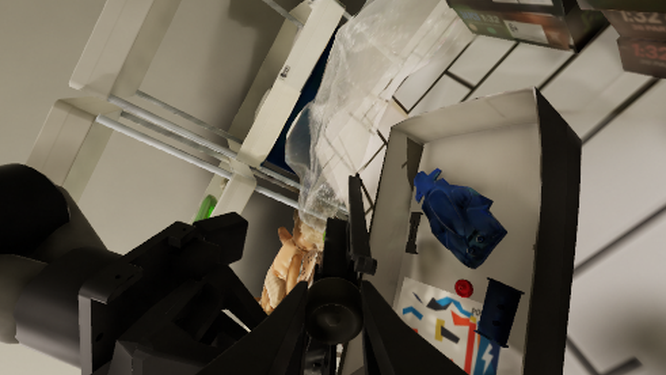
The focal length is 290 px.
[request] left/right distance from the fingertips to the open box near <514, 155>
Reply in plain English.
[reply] About 0.14 meters to the right.
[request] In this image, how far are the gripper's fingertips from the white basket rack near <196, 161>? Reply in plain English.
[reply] Estimated at 0.43 meters.
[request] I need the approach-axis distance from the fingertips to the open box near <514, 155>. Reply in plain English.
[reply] 0.14 meters from the fingertips.
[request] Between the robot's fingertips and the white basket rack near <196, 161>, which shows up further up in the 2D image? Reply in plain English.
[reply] In the 2D image, the white basket rack near <196, 161> appears further up.
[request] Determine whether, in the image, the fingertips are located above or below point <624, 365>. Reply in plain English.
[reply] The fingertips appear above point <624, 365> in the image.
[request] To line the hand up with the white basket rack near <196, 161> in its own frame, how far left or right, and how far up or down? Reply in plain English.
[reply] Move the gripper 0.23 meters to the left and 0.06 meters down.
